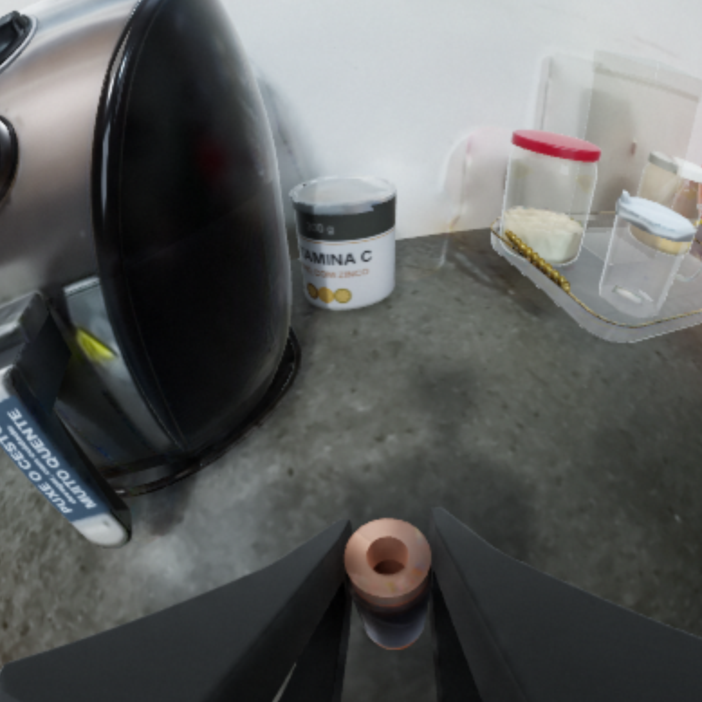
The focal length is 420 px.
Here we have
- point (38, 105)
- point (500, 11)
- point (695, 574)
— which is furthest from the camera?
point (500, 11)

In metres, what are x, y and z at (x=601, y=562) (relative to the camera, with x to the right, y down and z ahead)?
(0.141, 0.119, 0.187)

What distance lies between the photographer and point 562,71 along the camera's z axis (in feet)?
1.373

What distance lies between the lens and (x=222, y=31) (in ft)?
0.567

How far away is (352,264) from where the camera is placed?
0.365 m

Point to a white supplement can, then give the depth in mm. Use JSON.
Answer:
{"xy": [325, 244], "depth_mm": 355}

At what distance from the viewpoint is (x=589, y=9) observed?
14.26 inches

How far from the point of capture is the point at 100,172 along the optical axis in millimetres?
138

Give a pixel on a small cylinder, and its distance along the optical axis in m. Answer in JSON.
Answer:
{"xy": [394, 592], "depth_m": 0.065}

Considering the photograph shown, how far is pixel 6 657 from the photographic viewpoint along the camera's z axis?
0.155 meters

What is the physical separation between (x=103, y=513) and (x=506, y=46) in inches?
22.58

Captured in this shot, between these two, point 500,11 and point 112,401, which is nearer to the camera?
point 112,401

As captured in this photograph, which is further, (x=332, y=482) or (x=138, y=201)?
(x=332, y=482)

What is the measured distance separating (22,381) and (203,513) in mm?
148

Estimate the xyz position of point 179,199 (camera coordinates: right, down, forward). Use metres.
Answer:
(-0.078, -0.069, 0.172)

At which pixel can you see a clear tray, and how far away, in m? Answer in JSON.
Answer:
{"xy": [560, 282], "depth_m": 0.354}

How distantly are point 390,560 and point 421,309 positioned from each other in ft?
1.065

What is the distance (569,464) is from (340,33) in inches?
17.55

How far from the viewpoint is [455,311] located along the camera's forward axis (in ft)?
1.261

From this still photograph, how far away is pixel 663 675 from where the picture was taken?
0.63 inches
